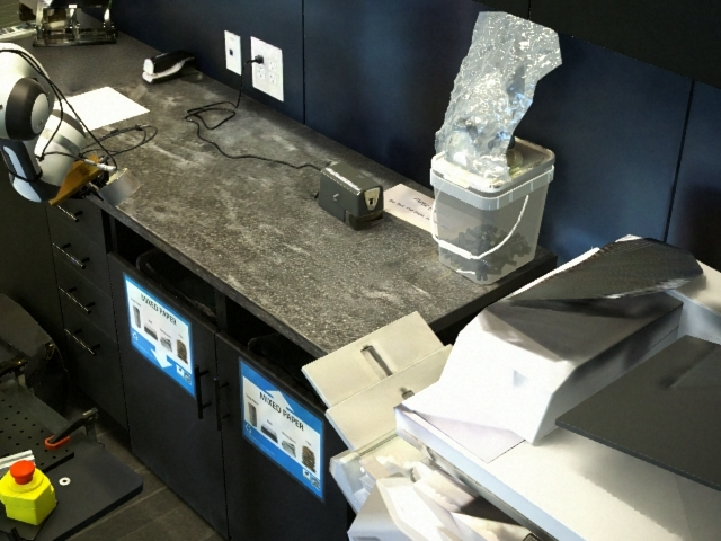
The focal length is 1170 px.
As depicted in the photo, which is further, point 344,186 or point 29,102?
point 344,186

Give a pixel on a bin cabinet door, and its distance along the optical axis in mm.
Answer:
(192, 457), 3007 mm

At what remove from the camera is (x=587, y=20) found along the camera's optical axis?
1.928m

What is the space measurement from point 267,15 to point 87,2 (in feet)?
2.665

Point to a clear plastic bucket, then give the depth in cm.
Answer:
(480, 229), 243.3 cm

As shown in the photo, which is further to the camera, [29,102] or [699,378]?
[29,102]

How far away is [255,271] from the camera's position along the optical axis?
2.554 metres

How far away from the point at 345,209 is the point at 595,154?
597 mm

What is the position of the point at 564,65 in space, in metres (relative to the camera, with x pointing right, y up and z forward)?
(0.421, 0.421, 2.417)

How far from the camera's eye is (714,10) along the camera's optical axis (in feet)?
5.720

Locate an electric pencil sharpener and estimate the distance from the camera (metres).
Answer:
[348, 202], 2.690 metres

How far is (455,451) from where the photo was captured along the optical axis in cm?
176.4

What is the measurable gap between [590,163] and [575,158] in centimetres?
4.2

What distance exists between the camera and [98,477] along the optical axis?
6.756ft

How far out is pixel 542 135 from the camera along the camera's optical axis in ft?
8.312

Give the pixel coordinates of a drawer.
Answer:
(103, 367)

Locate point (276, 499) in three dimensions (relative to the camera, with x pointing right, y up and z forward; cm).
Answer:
(-19.5, -53.4, 272.9)

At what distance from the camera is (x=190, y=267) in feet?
8.567

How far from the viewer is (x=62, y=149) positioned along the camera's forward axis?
7.584ft

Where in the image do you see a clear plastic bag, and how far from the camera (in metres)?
[475,148], 2.416 metres

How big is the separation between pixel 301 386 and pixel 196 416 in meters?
0.460

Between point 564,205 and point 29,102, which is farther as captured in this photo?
point 564,205
